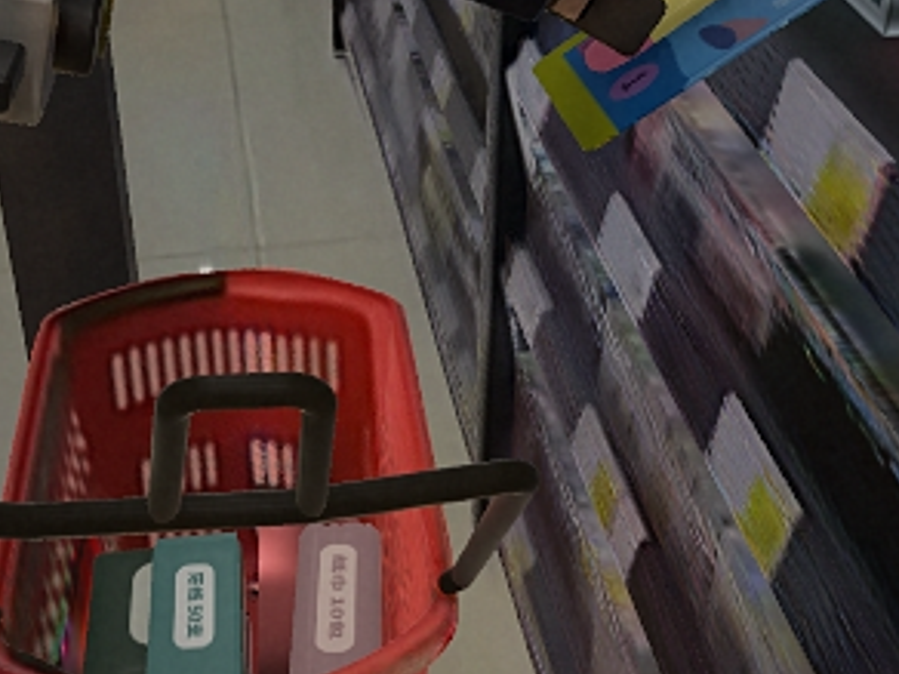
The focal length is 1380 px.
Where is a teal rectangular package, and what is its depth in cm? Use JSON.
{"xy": [195, 657], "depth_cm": 105.7}
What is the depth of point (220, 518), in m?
0.64
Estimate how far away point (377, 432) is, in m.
1.26
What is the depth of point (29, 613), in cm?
98.5
